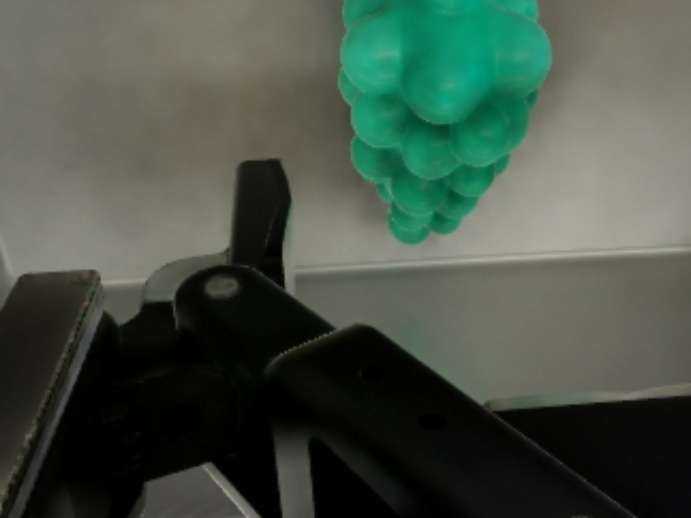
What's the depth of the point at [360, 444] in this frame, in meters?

I'd estimate 0.088 meters.

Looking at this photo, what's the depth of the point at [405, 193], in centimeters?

20.1 centimeters or so.

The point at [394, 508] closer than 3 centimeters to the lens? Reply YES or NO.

NO

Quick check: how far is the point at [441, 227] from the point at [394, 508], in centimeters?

They're about 13.8 centimeters apart.

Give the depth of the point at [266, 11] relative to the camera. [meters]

That's 0.208 meters.

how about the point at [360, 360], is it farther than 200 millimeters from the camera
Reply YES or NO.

NO

